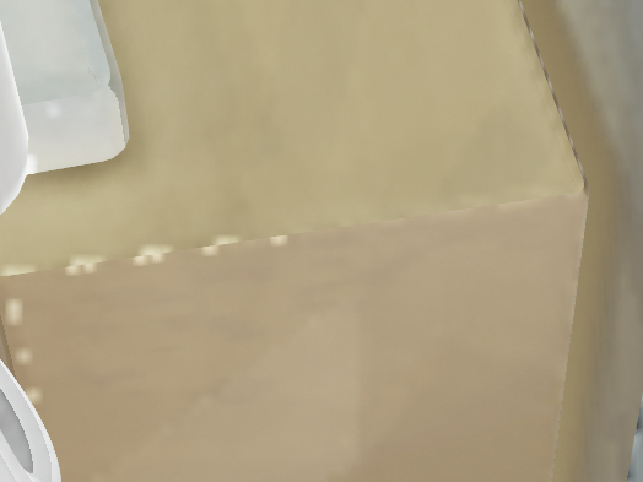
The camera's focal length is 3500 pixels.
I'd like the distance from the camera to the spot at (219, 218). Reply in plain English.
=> I'd estimate 55.0 centimetres.
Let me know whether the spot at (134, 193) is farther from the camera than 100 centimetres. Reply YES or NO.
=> NO.
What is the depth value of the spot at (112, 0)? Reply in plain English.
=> Depth: 56.7 centimetres.
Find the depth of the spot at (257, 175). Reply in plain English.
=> The depth is 55.4 centimetres.
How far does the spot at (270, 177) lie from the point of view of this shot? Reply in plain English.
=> Its depth is about 55.3 centimetres.
